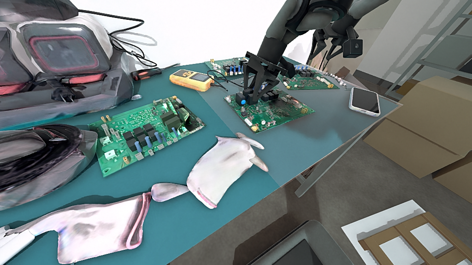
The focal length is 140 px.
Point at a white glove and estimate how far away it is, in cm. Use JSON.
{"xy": [121, 230], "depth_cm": 18.1}
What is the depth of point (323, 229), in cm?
67.5
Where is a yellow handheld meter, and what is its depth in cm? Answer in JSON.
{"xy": [182, 79], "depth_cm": 44.9}
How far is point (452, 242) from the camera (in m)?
0.778
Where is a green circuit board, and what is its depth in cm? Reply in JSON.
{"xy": [272, 103], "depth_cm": 40.4}
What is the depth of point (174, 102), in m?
0.394
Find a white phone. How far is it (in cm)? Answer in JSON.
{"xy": [359, 102], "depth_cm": 43.2}
